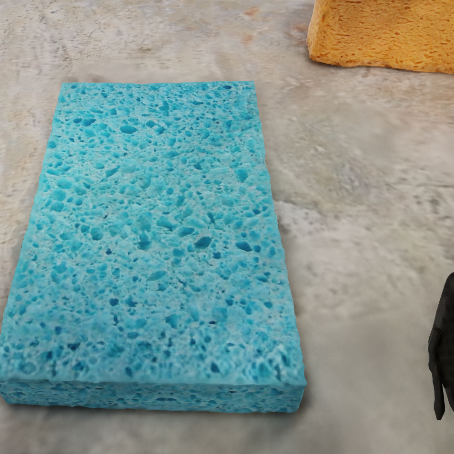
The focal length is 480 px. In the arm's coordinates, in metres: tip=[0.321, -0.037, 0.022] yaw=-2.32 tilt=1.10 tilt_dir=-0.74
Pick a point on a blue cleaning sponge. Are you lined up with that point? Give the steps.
Blue cleaning sponge: at (100, 302)
Spot straight below the gripper: (145, 432)
Error right in the picture ≈ -0.012 m
Error up in the picture ≈ 0.029 m
Picture right, in the arm's axes = (cos(yaw), sin(yaw)) = (cos(-2.32), sin(-2.32)) = (-0.681, -0.732)
Picture up, in the arm's axes = (-sin(yaw), cos(yaw)) = (0.732, -0.681)
Move = error right × picture right + error up × picture up = -0.012 × (-0.681, -0.732) + 0.029 × (0.732, -0.681) = (0.029, -0.011) m
New position = tip + move = (0.321, -0.037) + (0.029, -0.011) = (0.350, -0.048) m
Distance to move = √(0.029² + (-0.011)²) = 0.031 m
Lined up (within 0.02 m)? 0.031 ≥ 0.02, so no
